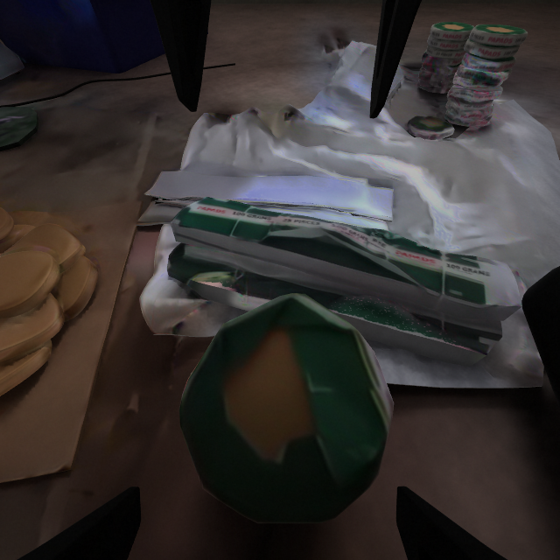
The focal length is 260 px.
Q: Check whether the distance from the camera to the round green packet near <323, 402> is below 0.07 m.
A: No
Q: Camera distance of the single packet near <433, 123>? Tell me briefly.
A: 0.568 m.
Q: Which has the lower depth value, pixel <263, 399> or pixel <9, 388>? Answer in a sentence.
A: Pixel <263, 399> sits closer.
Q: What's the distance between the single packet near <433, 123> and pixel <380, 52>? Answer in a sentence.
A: It's about 0.571 m.
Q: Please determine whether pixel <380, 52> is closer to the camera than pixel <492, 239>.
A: Yes
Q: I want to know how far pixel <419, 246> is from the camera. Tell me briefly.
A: 0.298 m from the camera.
